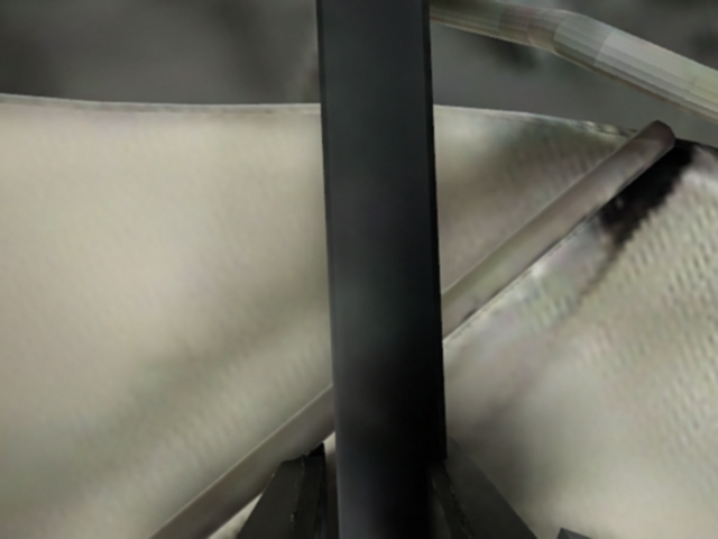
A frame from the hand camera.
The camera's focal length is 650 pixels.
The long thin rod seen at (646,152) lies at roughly 10.3 cm from the camera.
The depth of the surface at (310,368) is 10.4 cm.
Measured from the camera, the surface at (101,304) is 10.1 cm away.
